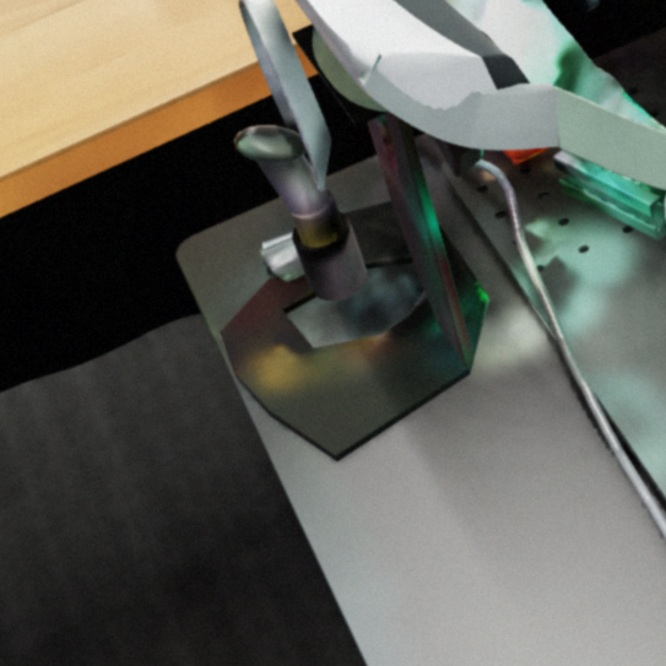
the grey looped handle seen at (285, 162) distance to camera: 112.0 cm.
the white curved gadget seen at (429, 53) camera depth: 97.2 cm.
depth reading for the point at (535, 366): 109.7 cm.
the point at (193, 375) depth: 243.5 cm.
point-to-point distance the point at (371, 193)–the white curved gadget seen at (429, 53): 26.2 cm.
